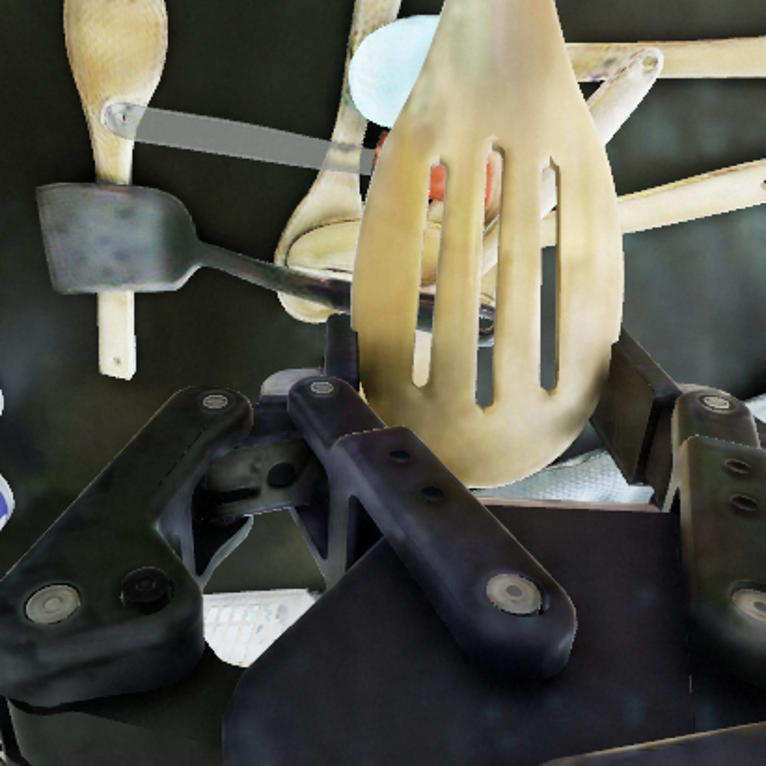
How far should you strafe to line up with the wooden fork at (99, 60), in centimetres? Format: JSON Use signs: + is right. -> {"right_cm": -18.1}
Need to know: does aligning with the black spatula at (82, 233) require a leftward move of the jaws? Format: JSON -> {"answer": true}
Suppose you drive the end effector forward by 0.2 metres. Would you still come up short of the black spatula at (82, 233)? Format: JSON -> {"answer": true}
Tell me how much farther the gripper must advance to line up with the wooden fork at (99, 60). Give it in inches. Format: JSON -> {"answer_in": 11.3}
